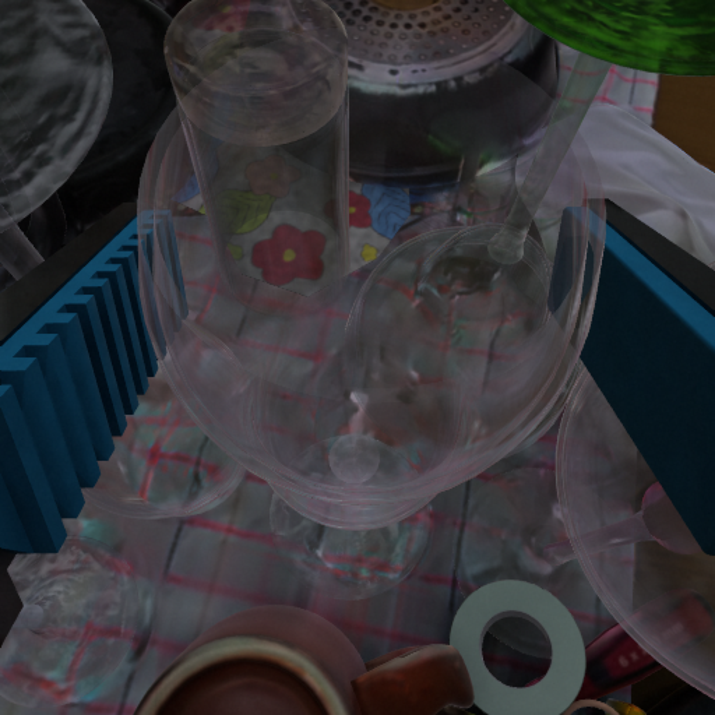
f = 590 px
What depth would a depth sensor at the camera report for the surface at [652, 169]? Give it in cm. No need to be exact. 33
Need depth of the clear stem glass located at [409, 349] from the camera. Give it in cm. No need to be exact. 14
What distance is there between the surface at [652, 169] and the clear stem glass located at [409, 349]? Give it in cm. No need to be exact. 26
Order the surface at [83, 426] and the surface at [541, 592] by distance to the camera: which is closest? surface at [83, 426]
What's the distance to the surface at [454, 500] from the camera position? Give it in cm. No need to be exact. 27
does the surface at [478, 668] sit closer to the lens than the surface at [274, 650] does nope
